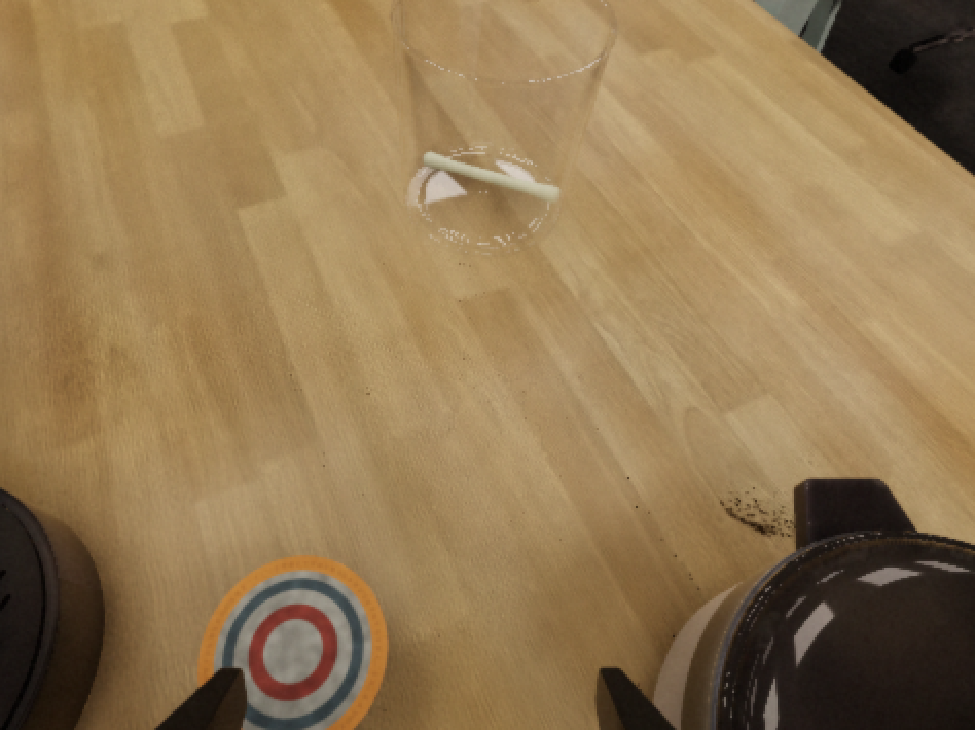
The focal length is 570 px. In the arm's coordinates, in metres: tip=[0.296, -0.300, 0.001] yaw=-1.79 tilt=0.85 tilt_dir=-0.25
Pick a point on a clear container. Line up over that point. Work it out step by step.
Clear container: pixel (492, 107)
Spot straight below the gripper: (424, 696)
Error right in the picture ≈ 0.021 m
Error up in the picture ≈ 0.190 m
Picture right, in the arm's axes = (cos(yaw), sin(yaw)) = (cos(-1.79), sin(-1.79)) = (-0.217, -0.976)
Picture up, in the arm's axes = (-sin(yaw), cos(yaw)) = (0.976, -0.217)
Move = error right × picture right + error up × picture up = 0.021 × (-0.217, -0.976) + 0.190 × (0.976, -0.217) = (0.181, -0.062) m
Goal = tip + move = (0.296, -0.300) + (0.181, -0.062) = (0.477, -0.362) m
Length of the move = √(0.181² + (-0.062)²) = 0.191 m
Lined up already (within 0.02 m)? 0.191 ≥ 0.02, so no
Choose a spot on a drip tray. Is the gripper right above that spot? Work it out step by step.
Drip tray: pixel (54, 691)
Spot straight below the gripper: (424, 696)
Error right in the picture ≈ -0.108 m
Error up in the picture ≈ 0.002 m
Picture right, in the arm's axes = (cos(yaw), sin(yaw)) = (cos(-1.79), sin(-1.79)) = (-0.217, -0.976)
Picture up, in the arm's axes = (-sin(yaw), cos(yaw)) = (0.976, -0.217)
Move = error right × picture right + error up × picture up = -0.108 × (-0.217, -0.976) + 0.002 × (0.976, -0.217) = (0.025, 0.105) m
Goal = tip + move = (0.296, -0.300) + (0.025, 0.105) = (0.321, -0.195) m
Length of the move = √(0.025² + 0.105²) = 0.108 m
Lined up (within 0.02 m)? 0.108 ≥ 0.02, so no
